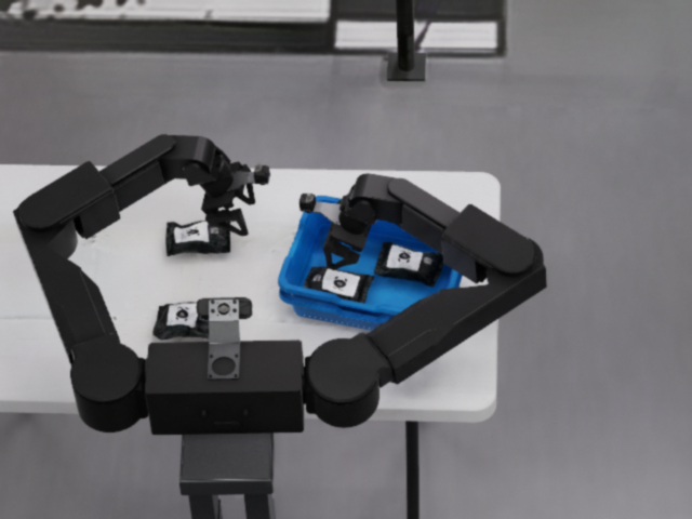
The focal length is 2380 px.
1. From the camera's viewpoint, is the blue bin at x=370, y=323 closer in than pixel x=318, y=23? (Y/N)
Y
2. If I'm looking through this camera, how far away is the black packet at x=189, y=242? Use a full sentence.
The depth of the black packet at x=189, y=242 is 4.55m.
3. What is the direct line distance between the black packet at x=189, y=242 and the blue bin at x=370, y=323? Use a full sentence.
The distance separating the black packet at x=189, y=242 and the blue bin at x=370, y=323 is roughly 0.40m.
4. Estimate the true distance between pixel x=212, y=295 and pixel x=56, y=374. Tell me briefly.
Straight-line distance, pixel x=212, y=295 to pixel x=56, y=374: 0.33m.
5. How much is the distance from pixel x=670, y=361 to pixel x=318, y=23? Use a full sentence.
Going straight from pixel x=670, y=361 to pixel x=318, y=23 covers 1.36m.
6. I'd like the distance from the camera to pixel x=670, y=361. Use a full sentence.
In camera coordinates, pixel x=670, y=361 has a depth of 5.31m.
